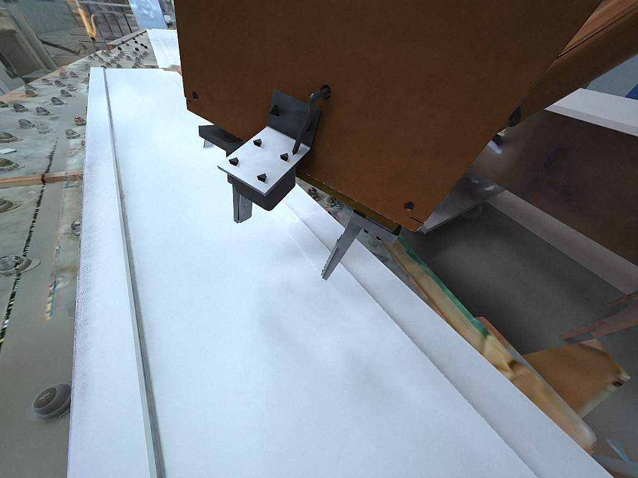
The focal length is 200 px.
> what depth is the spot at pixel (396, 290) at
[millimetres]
That's 236 mm.
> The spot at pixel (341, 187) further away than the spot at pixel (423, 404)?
no
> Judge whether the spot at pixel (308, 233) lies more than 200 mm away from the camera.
yes
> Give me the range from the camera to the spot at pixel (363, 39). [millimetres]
Somewhere near 73 mm.
